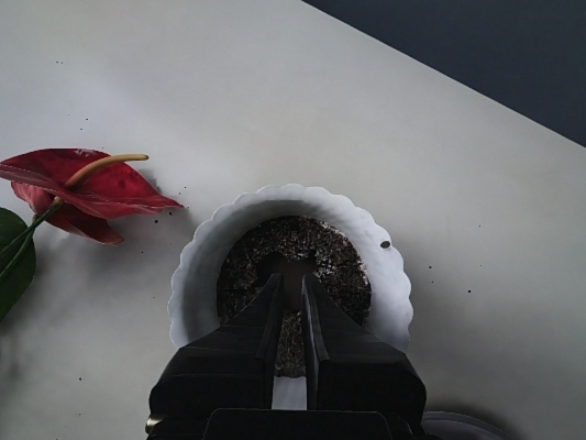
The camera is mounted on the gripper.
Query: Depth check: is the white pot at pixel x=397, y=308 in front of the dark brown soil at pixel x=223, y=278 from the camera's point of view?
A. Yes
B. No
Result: A
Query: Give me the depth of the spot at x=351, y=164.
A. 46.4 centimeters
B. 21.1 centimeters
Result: B
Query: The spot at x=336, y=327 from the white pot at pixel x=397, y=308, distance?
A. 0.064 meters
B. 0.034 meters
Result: A
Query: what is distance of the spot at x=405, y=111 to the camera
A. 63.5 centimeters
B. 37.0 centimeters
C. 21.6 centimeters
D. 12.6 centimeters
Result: C
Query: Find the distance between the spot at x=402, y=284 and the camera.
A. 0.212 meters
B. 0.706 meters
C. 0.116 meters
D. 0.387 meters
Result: C
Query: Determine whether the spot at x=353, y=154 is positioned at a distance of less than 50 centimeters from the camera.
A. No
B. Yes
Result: B
